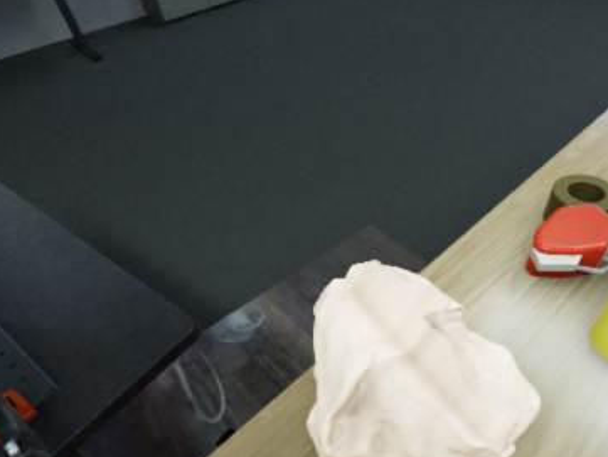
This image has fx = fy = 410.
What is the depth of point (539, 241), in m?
0.476
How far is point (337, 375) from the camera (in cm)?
32.0
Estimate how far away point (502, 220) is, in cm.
58.0
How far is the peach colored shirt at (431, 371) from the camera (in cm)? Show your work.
Actual size ~ 17.2 cm
Edge pixels: (315, 365), (525, 377)
Apparent size = sqrt((525 - 315)**2 + (377 - 365)**2) = 210 px
Depth = focal length * actual size / apparent size = 410 * 17.2 / 210 = 33.6 cm
